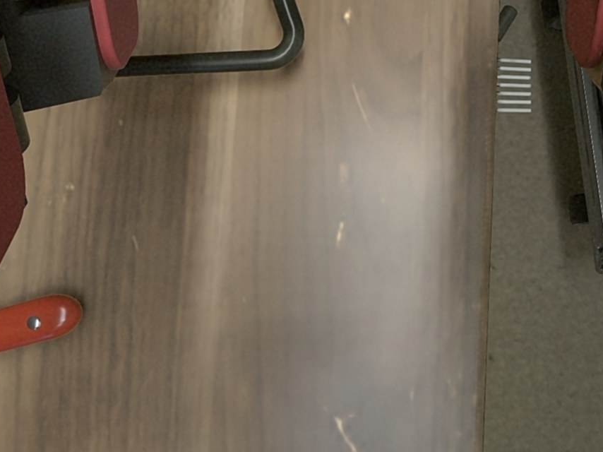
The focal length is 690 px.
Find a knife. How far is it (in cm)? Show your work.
Location: (8, 326)
Endpoints: (28, 300), (38, 342)
Apparent size = sqrt((38 - 28)^2 + (342 - 300)^2) = 43 px
True size: about 1.7 cm
Distance = focal length * true size / apparent size = 690 * 1.7 / 43 = 27.3 cm
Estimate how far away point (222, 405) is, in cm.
27.9
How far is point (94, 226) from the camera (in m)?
0.287
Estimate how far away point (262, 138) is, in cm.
29.1
